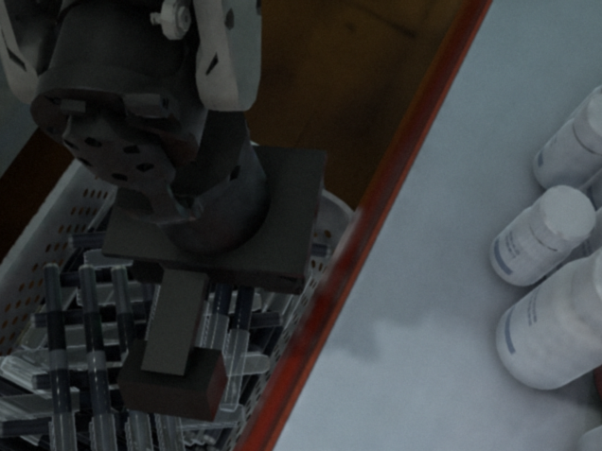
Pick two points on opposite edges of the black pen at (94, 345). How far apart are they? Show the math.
Actual size ≈ 8.9 cm
Edges: (85, 264), (102, 413)
Size in pixels = √((102 − 85)² + (413 − 264)²) = 150 px
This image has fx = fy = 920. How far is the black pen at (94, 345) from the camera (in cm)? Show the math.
Depth = focal length × actual size ÷ size in pixels = 920 × 8.9 ÷ 150 = 54.6 cm
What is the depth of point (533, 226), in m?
0.439
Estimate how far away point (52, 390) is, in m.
0.507
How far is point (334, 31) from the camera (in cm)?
74.4
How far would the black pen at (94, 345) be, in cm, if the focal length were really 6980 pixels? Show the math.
Depth = focal length × actual size ÷ size in pixels = 6980 × 8.9 ÷ 150 = 414.1 cm
